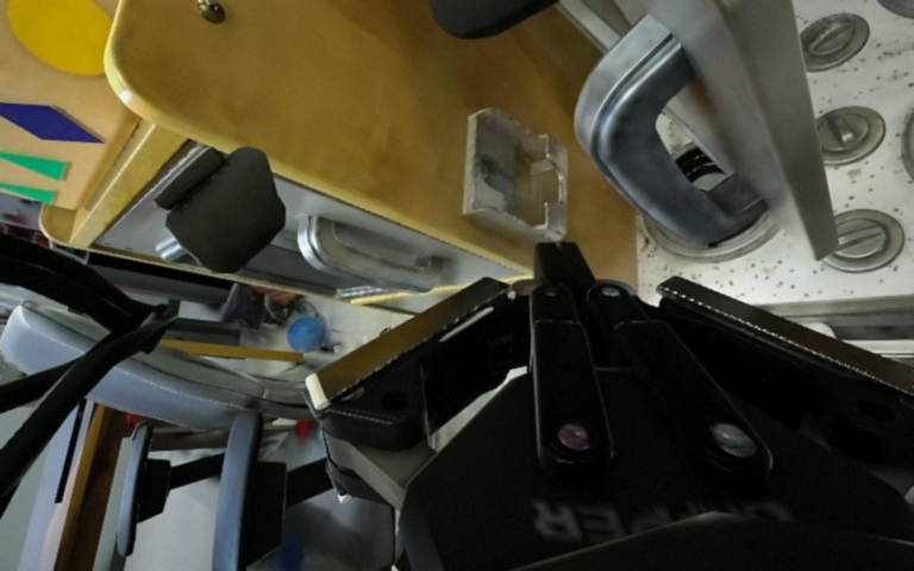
In the plane perpendicular to the gripper's axis, the tool must move to align with the spot at (315, 170) by 0.104 m to the left and 0.025 m up.
To line the gripper up with the spot at (577, 7) in its own frame, it must move 0.094 m up.
The spot at (327, 189) appears at a camera distance of 0.207 m.
The gap from the gripper tips to the hob knob near (853, 232) is around 0.326 m.
The left/right gap between the gripper fingers and the spot at (577, 7) measures 0.024 m to the right.
From the hand camera's perspective, the spot at (327, 189) is offset from the gripper centerline by 0.015 m up.
The TCP must translate sideways to align with the spot at (327, 189), by 0.102 m to the left.
